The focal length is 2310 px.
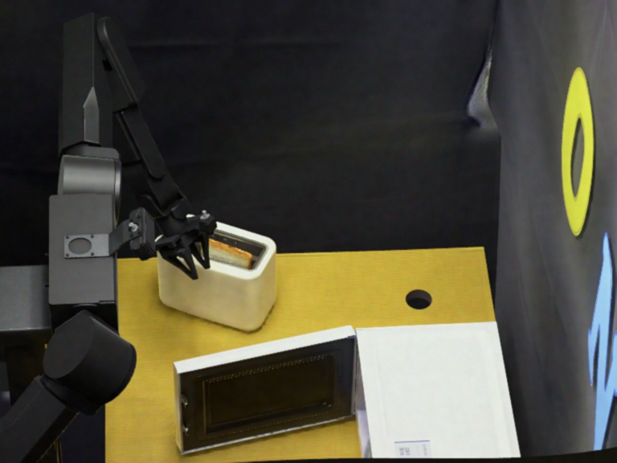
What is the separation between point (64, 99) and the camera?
4218 millimetres

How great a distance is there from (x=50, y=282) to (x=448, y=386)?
2.714 feet

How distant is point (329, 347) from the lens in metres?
4.375

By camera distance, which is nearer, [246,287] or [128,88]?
[128,88]

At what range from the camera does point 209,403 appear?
4.394 meters

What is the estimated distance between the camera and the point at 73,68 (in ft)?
13.971

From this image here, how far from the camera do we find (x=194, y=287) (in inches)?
183.74

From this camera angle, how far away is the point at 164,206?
4.427 m

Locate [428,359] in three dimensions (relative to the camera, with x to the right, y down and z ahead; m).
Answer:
(0.225, 0.240, 4.325)

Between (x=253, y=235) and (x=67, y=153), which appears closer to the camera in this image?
(x=67, y=153)

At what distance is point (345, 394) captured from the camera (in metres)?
4.485

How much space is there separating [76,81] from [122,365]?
0.661 m

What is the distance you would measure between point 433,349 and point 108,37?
84.2 centimetres

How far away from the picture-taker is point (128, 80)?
4324 mm

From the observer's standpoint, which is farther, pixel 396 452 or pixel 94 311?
pixel 396 452

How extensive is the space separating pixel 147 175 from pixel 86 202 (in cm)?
39.3

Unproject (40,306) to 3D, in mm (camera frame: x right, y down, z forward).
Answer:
(-463, 130, 3993)
